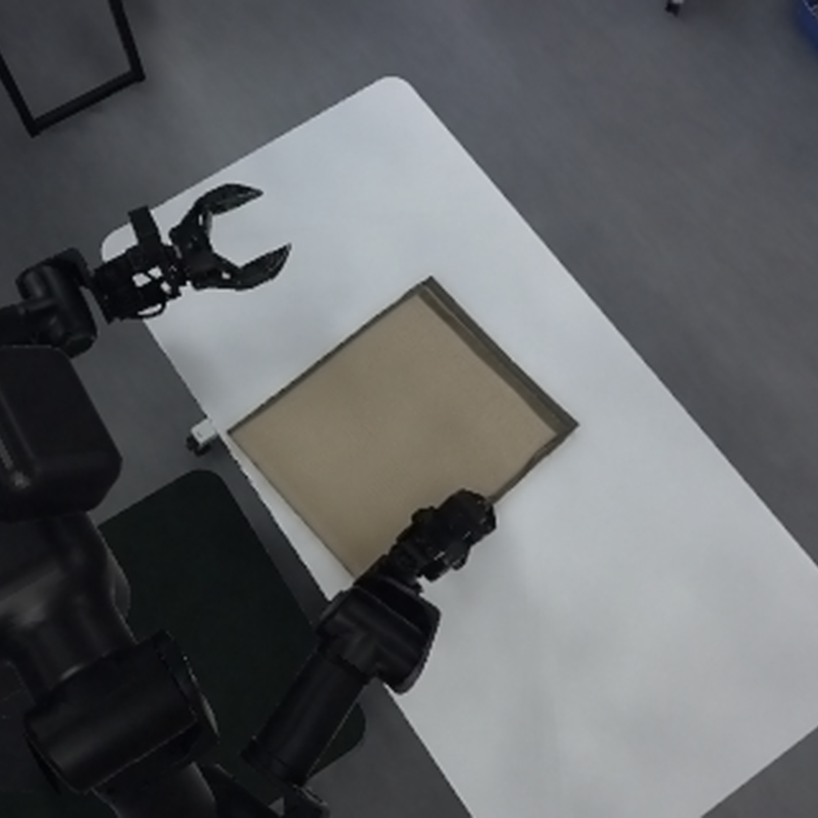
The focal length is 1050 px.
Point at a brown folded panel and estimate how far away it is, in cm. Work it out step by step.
Location: (412, 397)
Endpoints: (302, 518), (499, 347)
Apparent size = sqrt((499 - 302)**2 + (518 - 347)**2) = 261 px
Actual size ~ 39.6 cm
Depth = focal length * actual size / apparent size = 1050 * 39.6 / 261 = 159.3 cm
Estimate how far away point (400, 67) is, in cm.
276.5
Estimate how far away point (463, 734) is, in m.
1.40
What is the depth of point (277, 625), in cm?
191.6
